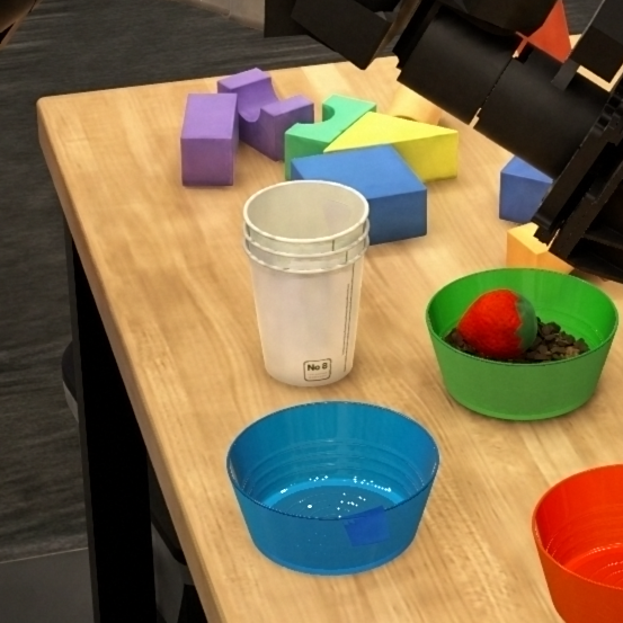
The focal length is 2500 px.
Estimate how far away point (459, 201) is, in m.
1.79
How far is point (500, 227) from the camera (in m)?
1.75
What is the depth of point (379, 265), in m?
1.70
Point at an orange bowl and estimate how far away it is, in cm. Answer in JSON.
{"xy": [593, 521], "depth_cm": 140.1}
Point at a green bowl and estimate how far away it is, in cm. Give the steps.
Pixel: (465, 384)
Edge pixels: (432, 344), (611, 344)
Span in pixels = 611 - 432 = 179 px
True span ≈ 10.9 cm
Distance = focal length · true span / span in pixels = 2500 · 10.9 / 179 = 152.2 cm
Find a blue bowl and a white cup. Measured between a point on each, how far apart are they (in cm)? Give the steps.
Blue bowl: at (329, 457), depth ≈ 146.4 cm
White cup: at (319, 336), depth ≈ 154.2 cm
Gap in the image plane ≈ 6.7 cm
Depth gap = 154.2 - 146.4 = 7.8 cm
Distance = √(gap in the image plane² + depth gap²) = √(6.7² + 7.8²) = 10.3 cm
